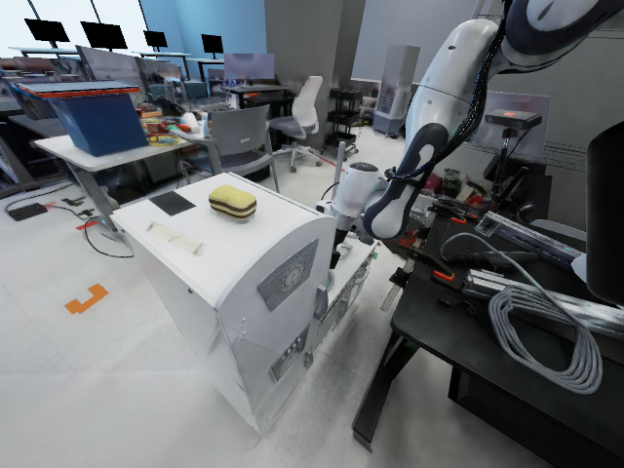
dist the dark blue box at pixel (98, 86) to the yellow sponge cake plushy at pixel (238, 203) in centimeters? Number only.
145.2

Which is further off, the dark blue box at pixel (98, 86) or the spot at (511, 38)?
dark blue box at pixel (98, 86)

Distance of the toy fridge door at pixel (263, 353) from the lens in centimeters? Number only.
42.3

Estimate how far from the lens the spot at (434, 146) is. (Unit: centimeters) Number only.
41.6

